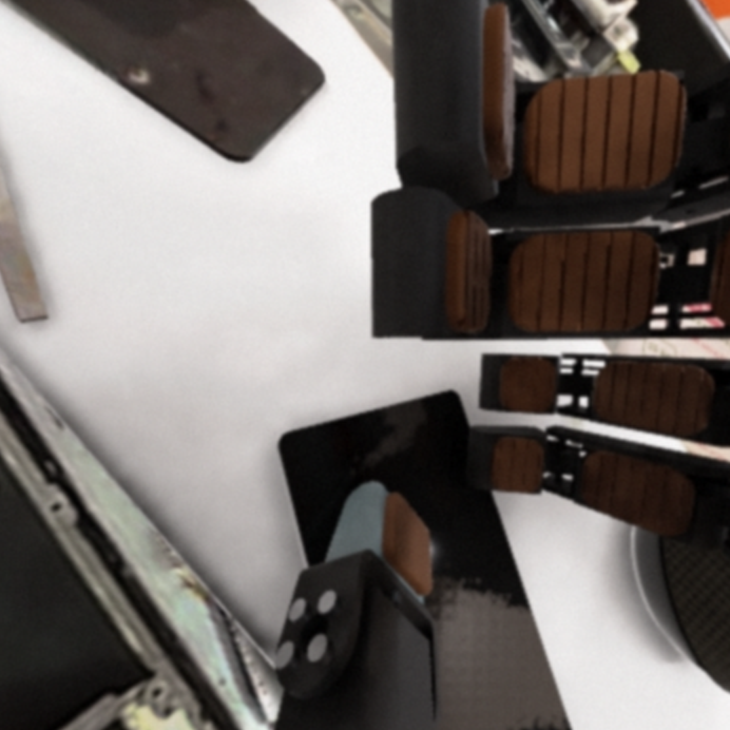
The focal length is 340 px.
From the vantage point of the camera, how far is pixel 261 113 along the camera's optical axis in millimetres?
134

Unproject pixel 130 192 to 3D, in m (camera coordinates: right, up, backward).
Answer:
(-0.070, 0.051, -0.106)

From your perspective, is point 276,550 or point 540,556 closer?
point 276,550

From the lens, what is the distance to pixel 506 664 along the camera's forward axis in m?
0.100

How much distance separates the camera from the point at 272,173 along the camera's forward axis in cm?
13.1

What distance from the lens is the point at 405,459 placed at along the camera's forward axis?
109 mm

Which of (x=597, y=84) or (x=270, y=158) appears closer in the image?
(x=597, y=84)

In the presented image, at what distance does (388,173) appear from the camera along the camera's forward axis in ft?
0.525

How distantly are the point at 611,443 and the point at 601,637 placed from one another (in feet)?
0.305

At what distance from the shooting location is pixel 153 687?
6.7 centimetres

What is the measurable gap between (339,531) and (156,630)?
0.142 ft

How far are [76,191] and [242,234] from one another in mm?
44

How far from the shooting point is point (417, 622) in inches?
2.92

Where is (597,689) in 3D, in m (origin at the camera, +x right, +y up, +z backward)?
(0.088, -0.122, -0.116)

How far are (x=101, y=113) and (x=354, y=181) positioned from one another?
0.086 meters

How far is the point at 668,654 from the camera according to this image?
0.449 feet

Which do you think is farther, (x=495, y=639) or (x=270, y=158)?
(x=270, y=158)
